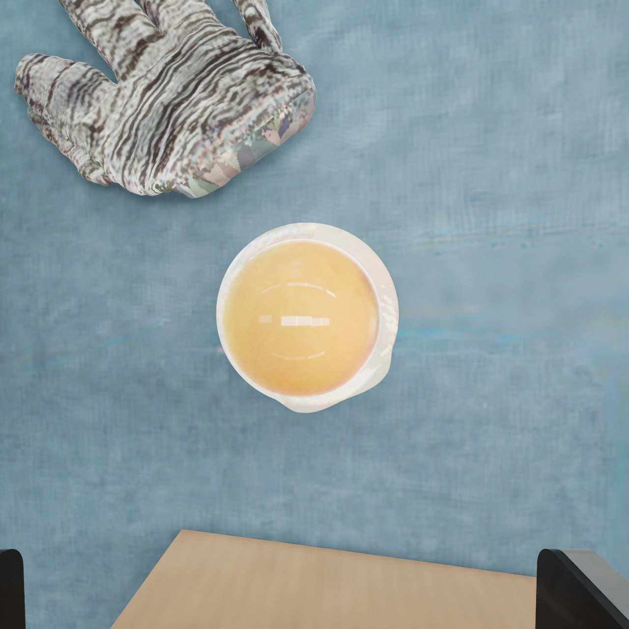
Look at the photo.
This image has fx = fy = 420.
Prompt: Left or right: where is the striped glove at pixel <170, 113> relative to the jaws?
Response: left

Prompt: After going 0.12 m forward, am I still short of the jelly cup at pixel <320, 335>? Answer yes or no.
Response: no

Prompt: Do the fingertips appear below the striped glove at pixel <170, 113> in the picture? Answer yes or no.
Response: yes

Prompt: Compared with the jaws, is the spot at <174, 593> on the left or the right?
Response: left

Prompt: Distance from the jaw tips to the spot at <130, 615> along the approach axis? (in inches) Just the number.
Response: 3

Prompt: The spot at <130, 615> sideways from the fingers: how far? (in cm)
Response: 7 to the left

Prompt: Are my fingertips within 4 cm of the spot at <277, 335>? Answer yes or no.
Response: no

